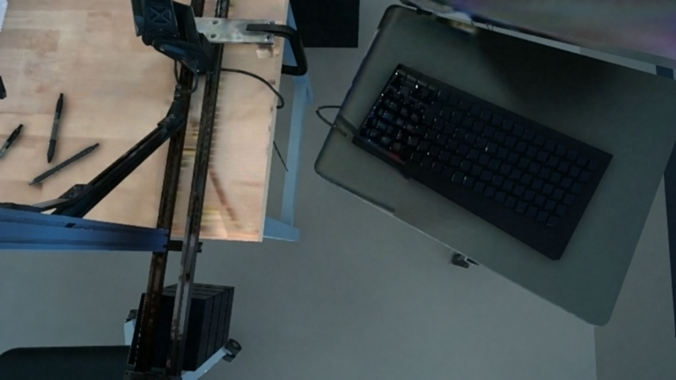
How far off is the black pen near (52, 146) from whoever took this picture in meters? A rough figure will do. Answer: Depth: 0.65 m.
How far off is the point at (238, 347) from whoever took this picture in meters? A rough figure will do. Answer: Depth: 1.34 m.
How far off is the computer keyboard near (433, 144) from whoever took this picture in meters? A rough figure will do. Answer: Depth: 0.55 m.
